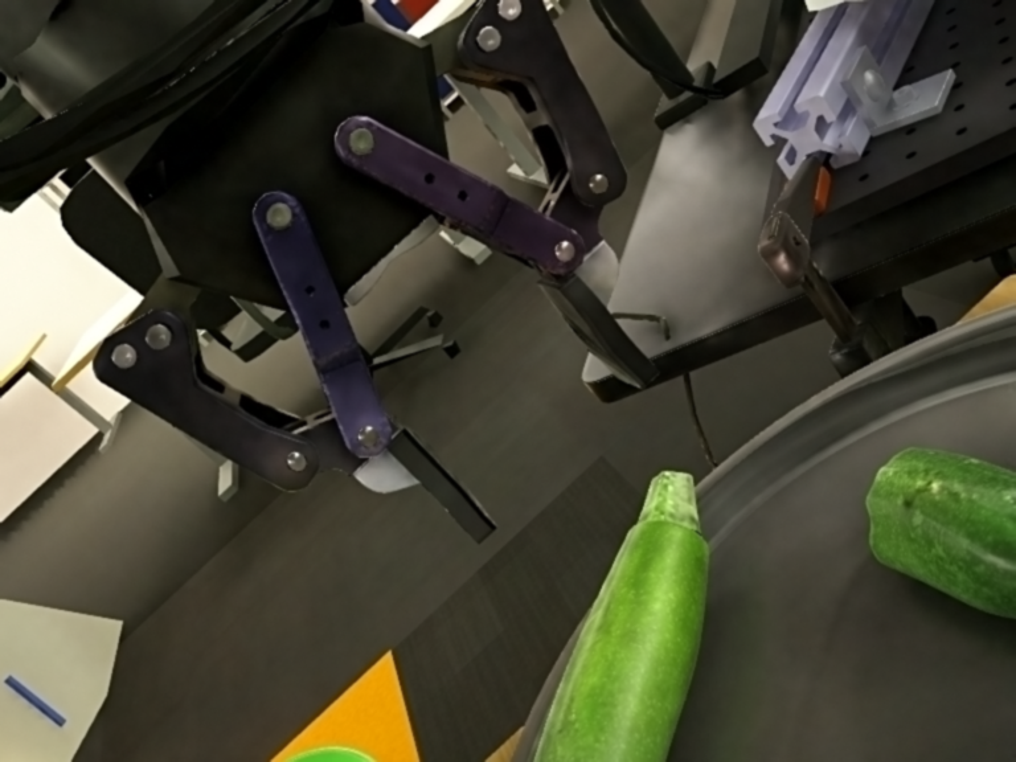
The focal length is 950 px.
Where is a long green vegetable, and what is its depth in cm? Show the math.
Location: (651, 623)
Opposite edges: (591, 611), (699, 646)
Apparent size = sqrt((699 - 591)^2 + (646 - 611)^2) = 114 px
True size: about 4.1 cm
Distance = focal length * true size / apparent size = 950 * 4.1 / 114 = 34.2 cm
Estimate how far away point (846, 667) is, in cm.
31.0
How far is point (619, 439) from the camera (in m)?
2.008
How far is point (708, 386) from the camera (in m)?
1.926
